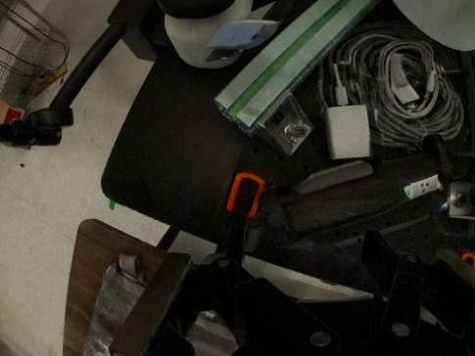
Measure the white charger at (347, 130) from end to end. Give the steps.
Actual span ≈ 4.7 cm
Opposite edges: (344, 105), (351, 158)
Span in the image = √((351 - 344)² + (158 - 105)²) = 53 px
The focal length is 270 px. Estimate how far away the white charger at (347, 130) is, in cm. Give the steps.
Depth = focal length · actual span / span in the image = 270 · 4.7 / 53 = 23.9 cm
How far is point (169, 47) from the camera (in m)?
0.28
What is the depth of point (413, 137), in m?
0.23
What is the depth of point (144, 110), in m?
0.27
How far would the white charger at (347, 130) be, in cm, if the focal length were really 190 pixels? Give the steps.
Depth = focal length · actual span / span in the image = 190 · 4.7 / 53 = 16.8 cm
